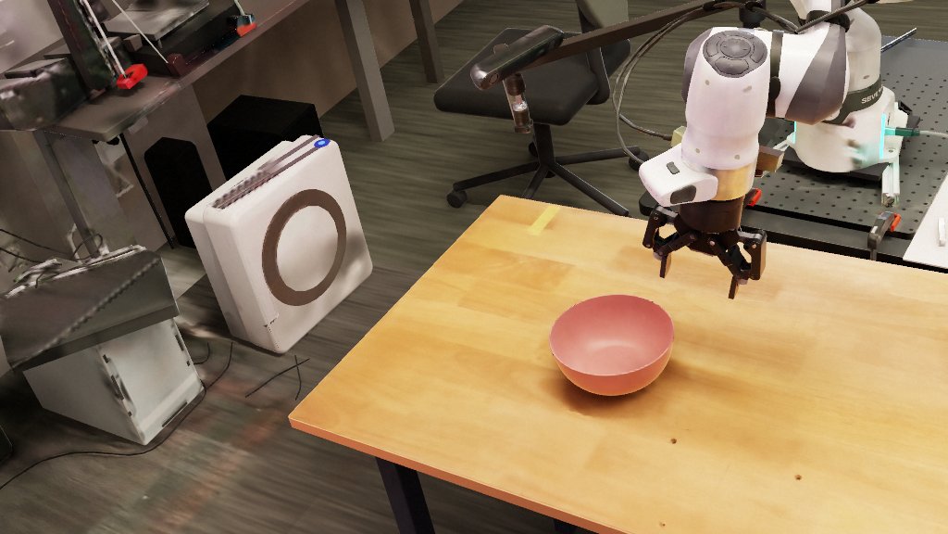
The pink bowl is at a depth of 1.52 m.
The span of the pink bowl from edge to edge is 0.17 m.
